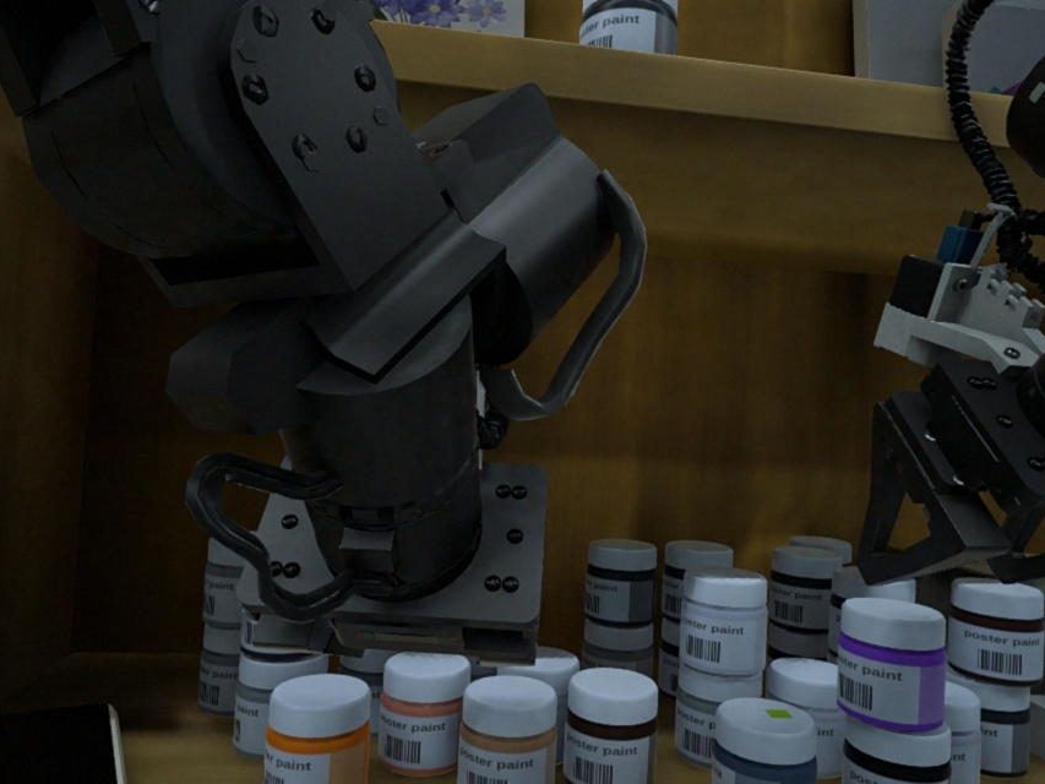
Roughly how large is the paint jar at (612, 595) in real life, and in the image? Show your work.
Real size ≈ 4.7 cm
Edge pixels: (585, 594), (655, 598)
Size in the image = sqrt((655 - 585)^2 + (598 - 594)^2) = 70 px
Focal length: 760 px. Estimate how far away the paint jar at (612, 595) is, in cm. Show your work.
Distance from the camera = focal length * real size / size in the image = 760 * 4.7 / 70 = 51.0 cm
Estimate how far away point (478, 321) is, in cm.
23.1
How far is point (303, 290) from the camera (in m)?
0.171
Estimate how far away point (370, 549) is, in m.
0.218
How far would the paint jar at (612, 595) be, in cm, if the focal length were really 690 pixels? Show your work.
Distance from the camera = focal length * real size / size in the image = 690 * 4.7 / 70 = 46.3 cm
